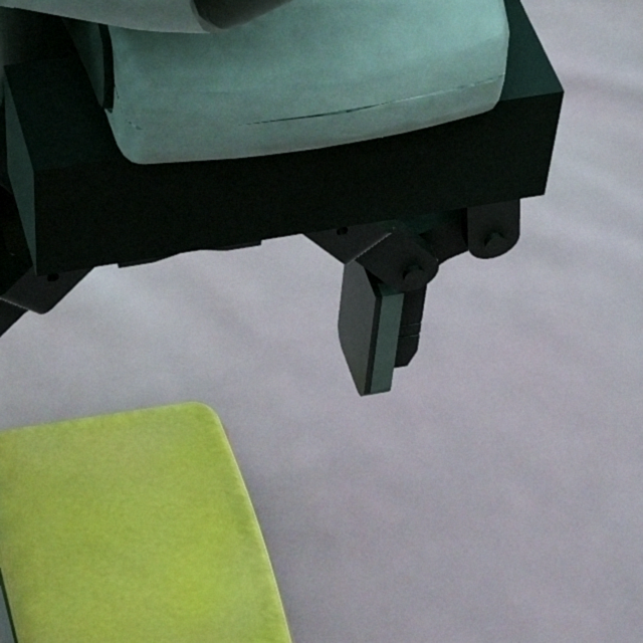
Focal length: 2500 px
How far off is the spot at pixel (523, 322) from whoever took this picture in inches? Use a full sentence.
The distance from the camera to the spot at pixel (523, 322) is 31.7 inches.

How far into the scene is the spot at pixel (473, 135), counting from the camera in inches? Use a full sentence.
Relative to the camera, the spot at pixel (473, 135) sits at a depth of 16.5 inches.

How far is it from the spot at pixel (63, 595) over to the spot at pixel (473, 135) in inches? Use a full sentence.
The distance from the spot at pixel (63, 595) to the spot at pixel (473, 135) is 11.9 inches.

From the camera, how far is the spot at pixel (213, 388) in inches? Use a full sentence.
In this image, the depth of the spot at pixel (213, 388) is roughly 30.7 inches.

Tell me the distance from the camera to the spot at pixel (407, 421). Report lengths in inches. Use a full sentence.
The range from the camera to the spot at pixel (407, 421) is 30.6 inches.

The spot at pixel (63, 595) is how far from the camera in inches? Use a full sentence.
The spot at pixel (63, 595) has a depth from the camera of 27.0 inches.

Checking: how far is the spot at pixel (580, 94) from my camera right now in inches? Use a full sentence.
Measured from the camera, the spot at pixel (580, 94) is 34.5 inches away.

